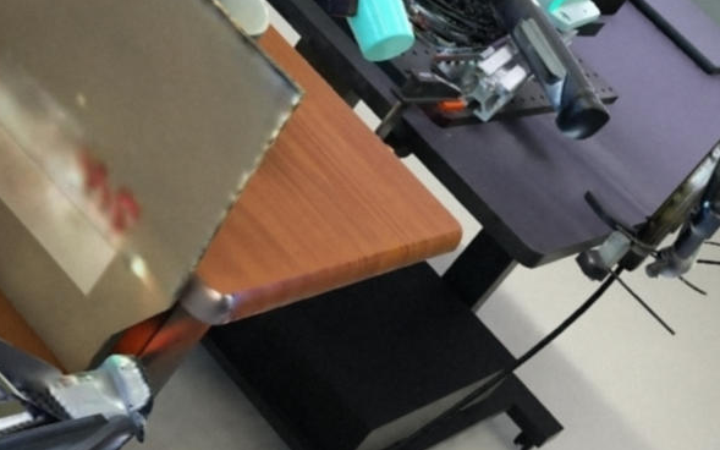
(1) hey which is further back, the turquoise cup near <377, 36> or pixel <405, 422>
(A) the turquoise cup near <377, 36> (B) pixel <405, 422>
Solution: B
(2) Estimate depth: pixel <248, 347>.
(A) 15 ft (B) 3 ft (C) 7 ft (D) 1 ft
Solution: C
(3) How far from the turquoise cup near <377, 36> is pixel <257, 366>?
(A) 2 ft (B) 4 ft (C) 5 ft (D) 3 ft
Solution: B
